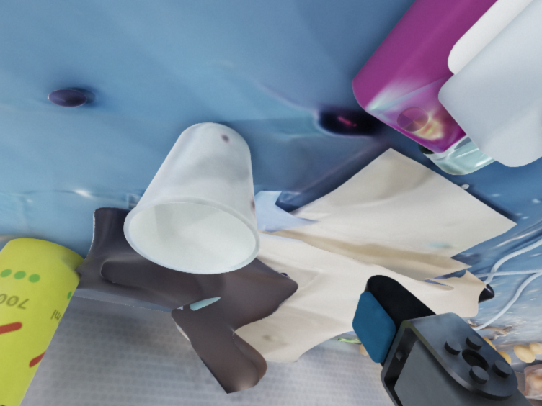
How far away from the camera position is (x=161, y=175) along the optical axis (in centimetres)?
13.4

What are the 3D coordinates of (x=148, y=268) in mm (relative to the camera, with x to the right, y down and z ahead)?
(-152, 81, 318)

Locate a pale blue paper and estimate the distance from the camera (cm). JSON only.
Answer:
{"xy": [264, 199], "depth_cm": 22.5}

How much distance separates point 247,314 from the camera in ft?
1.04

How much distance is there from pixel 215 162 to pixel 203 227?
0.06 m

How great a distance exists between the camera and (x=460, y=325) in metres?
0.09

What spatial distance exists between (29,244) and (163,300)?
0.579 ft

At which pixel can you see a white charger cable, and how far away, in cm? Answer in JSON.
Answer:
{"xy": [494, 270], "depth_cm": 30.3}

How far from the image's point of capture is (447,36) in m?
0.11

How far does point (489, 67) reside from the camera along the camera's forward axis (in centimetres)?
10.5

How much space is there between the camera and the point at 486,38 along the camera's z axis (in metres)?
0.11

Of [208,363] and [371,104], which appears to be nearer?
[371,104]

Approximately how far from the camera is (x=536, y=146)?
102 mm

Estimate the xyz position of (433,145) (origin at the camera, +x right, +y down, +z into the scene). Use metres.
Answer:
(0.087, -0.032, 0.146)

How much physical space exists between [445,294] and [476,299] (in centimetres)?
3.5

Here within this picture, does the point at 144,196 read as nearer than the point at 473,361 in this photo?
No

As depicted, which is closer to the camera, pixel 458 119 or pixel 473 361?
pixel 473 361

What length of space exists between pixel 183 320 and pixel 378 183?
34.6cm

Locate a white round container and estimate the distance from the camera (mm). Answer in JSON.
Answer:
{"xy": [210, 162], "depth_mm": 138}

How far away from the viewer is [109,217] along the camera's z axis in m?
0.22
